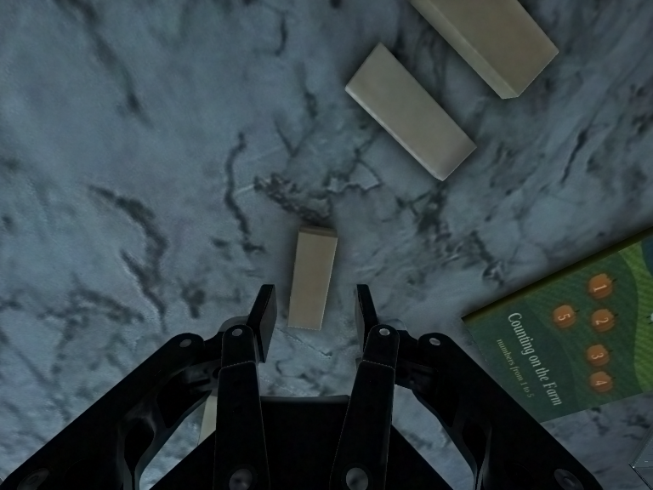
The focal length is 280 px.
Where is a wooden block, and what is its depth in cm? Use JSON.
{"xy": [311, 270], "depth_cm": 18.3}
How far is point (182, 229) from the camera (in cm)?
18.8
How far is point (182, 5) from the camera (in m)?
0.140
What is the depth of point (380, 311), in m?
0.216
